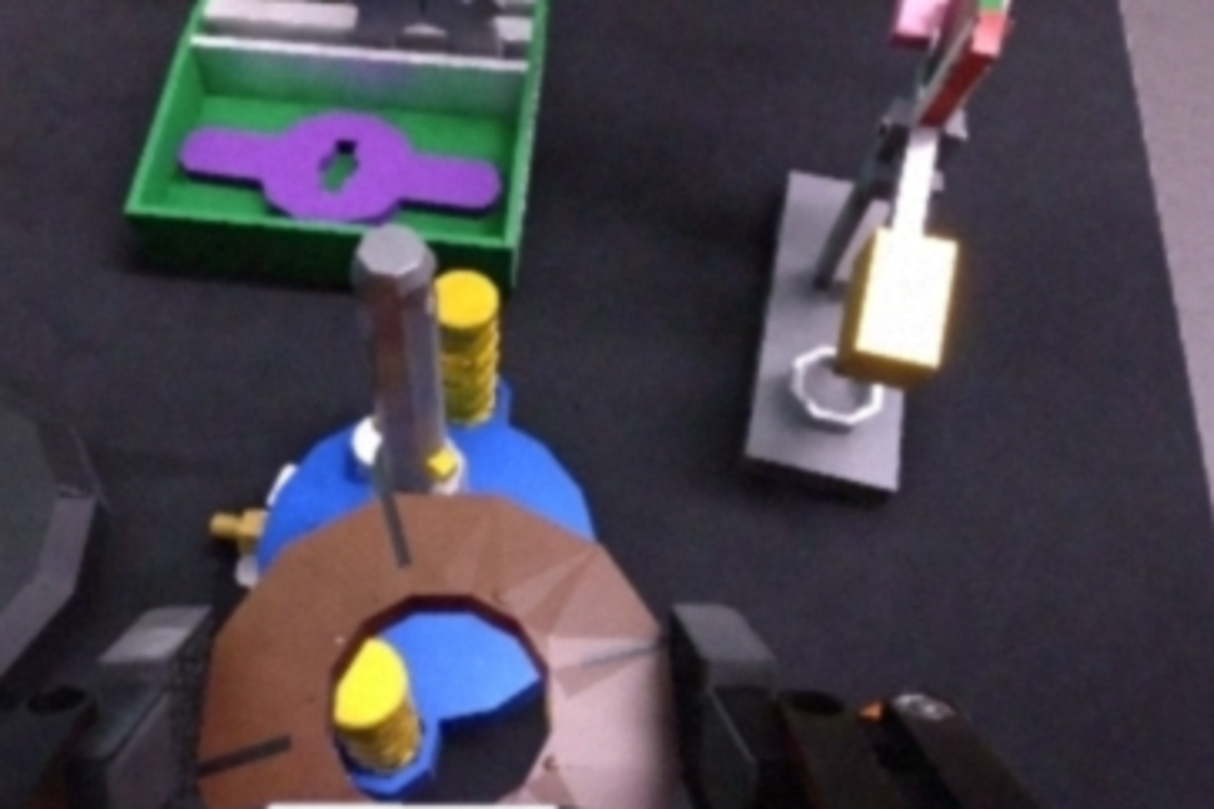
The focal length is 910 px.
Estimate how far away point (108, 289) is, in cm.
34.7
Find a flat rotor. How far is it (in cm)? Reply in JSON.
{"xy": [479, 8], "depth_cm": 33.7}
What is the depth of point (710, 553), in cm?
29.3
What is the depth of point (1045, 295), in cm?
34.5
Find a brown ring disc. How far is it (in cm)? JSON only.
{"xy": [637, 760], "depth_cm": 10.7}
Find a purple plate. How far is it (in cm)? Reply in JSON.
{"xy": [392, 168], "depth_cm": 34.6}
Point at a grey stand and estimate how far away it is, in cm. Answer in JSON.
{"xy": [857, 369], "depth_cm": 25.3}
